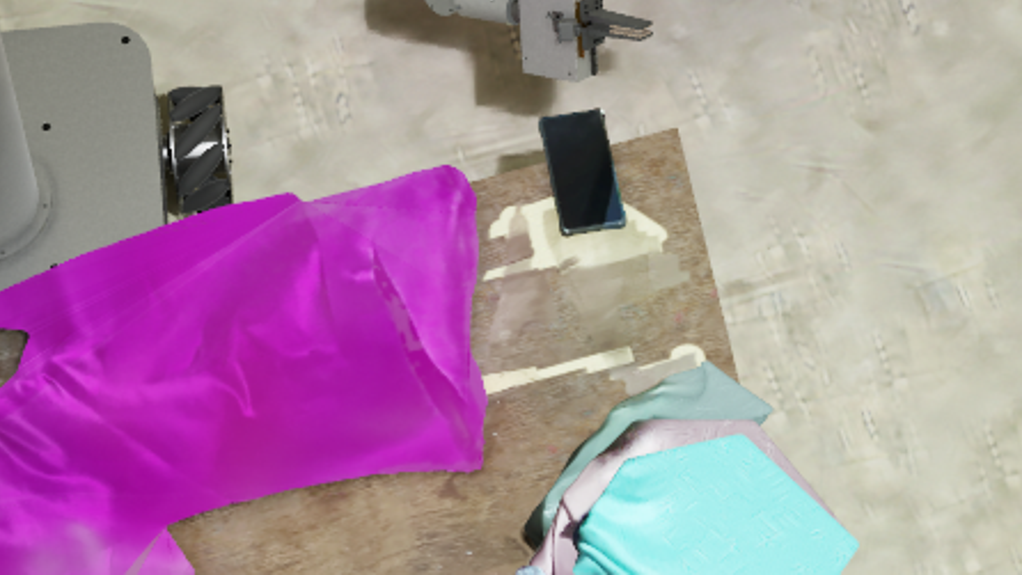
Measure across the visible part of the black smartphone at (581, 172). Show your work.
Physical size ≈ 8.0 cm
Opposite edges: (550, 179), (613, 166)
Size in the image = √((613 − 550)² + (179 − 166)²) = 64 px
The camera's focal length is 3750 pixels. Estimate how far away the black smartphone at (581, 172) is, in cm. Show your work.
Depth = focal length × physical size / size in the image = 3750 × 8.0 / 64 = 468.8 cm
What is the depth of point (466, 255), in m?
4.517
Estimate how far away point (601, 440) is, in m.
4.332
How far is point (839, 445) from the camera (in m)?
5.321
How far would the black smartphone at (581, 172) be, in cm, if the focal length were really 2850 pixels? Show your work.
Depth = focal length × physical size / size in the image = 2850 × 8.0 / 64 = 356.2 cm
